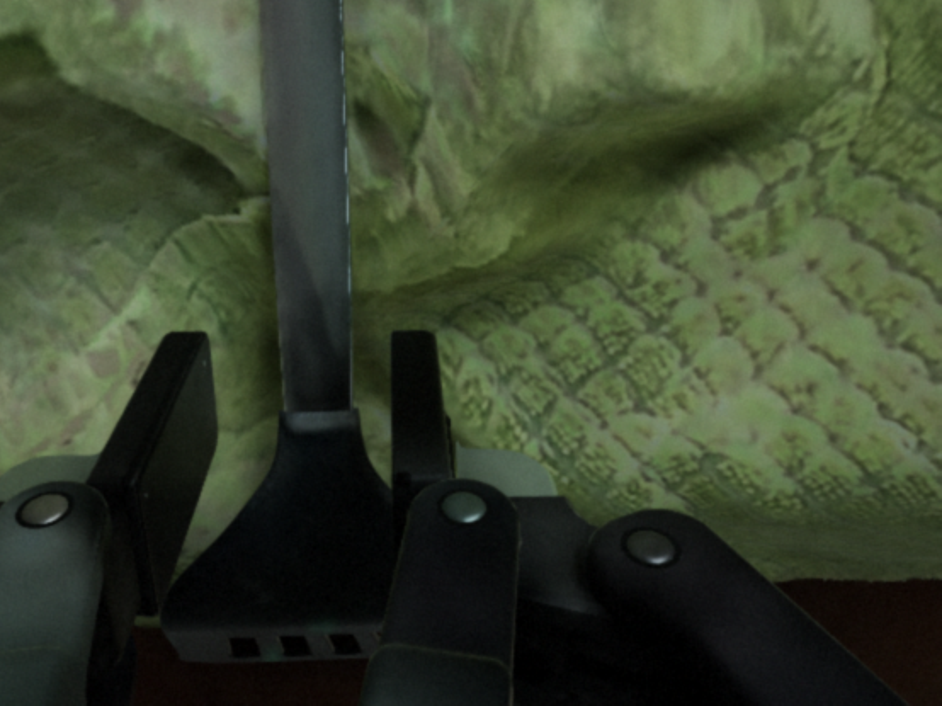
Q: lateral offset of the point at <657, 135> from the end effector's fingertips. Roughly is fine.
2 in right
Exercise: find the lateral displacement from the fingertips to the point at <595, 518>. Roughly is fine.
2 in right
aligned with the point at <667, 283> within 1.2 in?
nope
wrist camera vertical offset from the tool axis to the point at <595, 518>
Roughly is fine.
2 in down
In gripper-forward terms, how far away is the point at <657, 135> from the tips? Roughly is fine.
about 1 in
